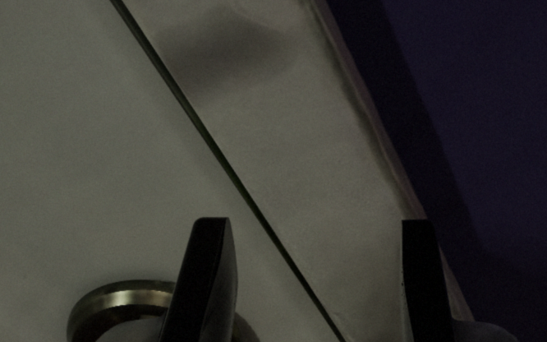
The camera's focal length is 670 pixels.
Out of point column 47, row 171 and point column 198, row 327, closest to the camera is point column 198, row 327.
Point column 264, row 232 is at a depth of 9 inches.
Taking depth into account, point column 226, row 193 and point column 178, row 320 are 4 inches apart.
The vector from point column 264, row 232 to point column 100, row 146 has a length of 2 inches.
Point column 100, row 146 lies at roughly 8 inches from the camera.
